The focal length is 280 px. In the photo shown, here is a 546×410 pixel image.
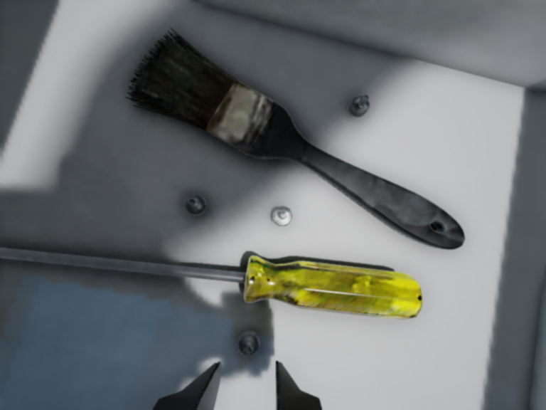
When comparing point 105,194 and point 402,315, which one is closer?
point 402,315

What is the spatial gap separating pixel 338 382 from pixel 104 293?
13.1 centimetres

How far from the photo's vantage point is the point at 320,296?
127 mm

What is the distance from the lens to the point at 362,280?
130 mm

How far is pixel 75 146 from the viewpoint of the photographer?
0.153m

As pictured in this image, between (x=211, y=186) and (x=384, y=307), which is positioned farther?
(x=211, y=186)

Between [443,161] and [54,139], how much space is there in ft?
0.727

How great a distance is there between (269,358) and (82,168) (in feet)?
0.471

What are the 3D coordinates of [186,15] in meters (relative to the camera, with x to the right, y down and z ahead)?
(-0.052, -0.113, 0.165)

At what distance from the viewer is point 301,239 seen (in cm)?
15.3

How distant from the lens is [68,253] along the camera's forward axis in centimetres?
14.6

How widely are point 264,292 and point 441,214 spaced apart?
0.103m

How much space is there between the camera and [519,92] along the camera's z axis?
0.170 metres

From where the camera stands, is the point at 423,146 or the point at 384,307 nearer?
the point at 384,307

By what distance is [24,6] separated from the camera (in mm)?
161

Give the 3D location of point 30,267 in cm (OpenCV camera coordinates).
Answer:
(-12.6, 3.2, 14.4)

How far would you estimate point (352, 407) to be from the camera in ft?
0.474
